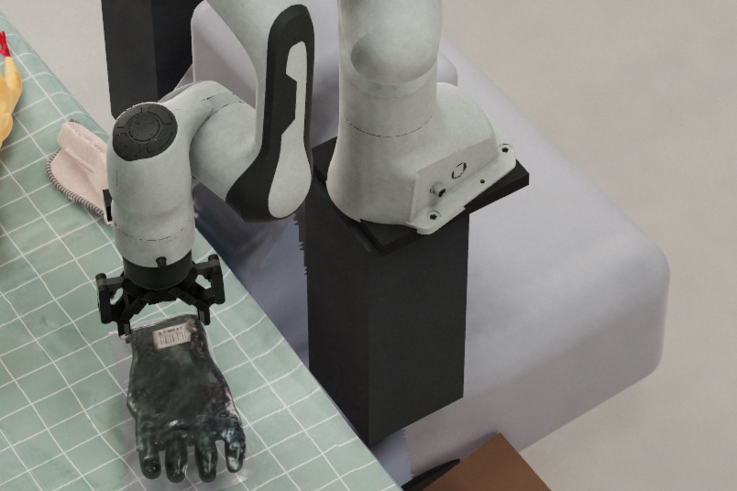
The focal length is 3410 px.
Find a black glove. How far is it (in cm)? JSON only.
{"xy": [157, 370], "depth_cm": 373.0}
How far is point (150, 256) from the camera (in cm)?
362.1
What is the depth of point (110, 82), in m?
4.50
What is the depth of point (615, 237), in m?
4.42
